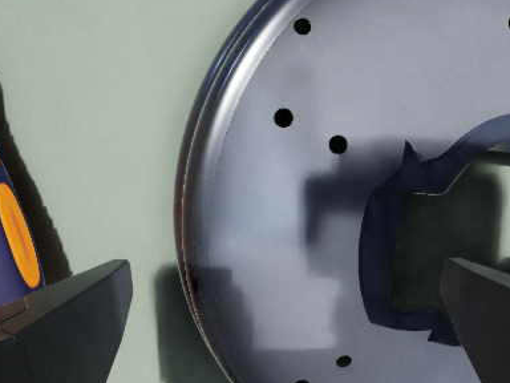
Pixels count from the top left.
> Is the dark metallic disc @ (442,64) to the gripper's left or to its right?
right
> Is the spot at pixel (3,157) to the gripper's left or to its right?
left
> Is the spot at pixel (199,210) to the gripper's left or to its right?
left
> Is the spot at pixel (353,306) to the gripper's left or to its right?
right
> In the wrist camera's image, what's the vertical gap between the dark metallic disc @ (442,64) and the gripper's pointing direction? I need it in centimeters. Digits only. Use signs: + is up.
5.8
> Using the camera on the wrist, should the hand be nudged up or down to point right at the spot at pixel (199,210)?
up
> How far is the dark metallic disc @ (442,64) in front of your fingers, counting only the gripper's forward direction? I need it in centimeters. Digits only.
2.3
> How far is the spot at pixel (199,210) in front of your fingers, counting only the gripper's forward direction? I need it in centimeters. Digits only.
2.0
